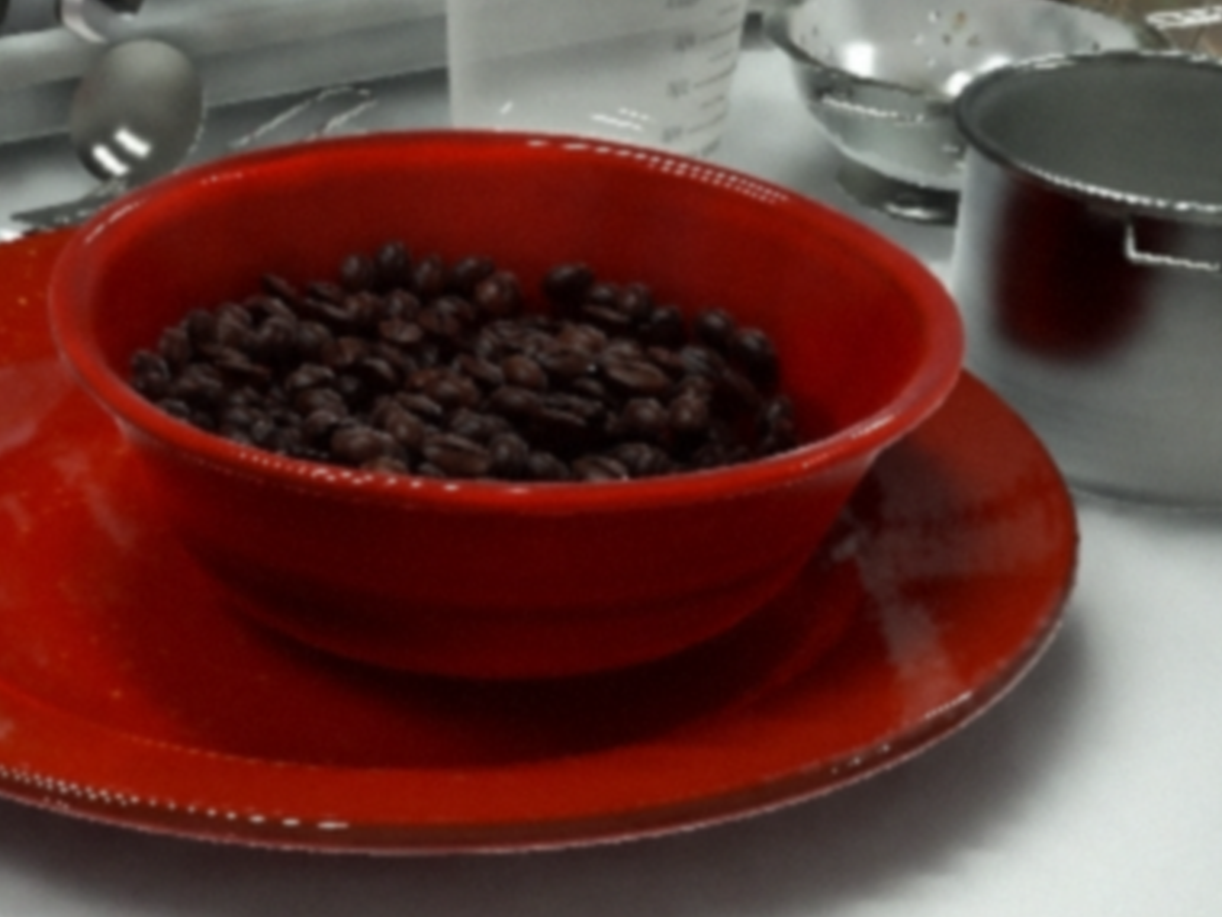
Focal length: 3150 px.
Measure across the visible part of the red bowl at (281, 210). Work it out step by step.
Physical size ≈ 14.0 cm
Opposite edges: (99, 403), (939, 403)
Size in pixels = 939 - 99 = 840 px
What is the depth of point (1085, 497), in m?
0.63
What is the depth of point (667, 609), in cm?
53.0
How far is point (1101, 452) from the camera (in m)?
0.62
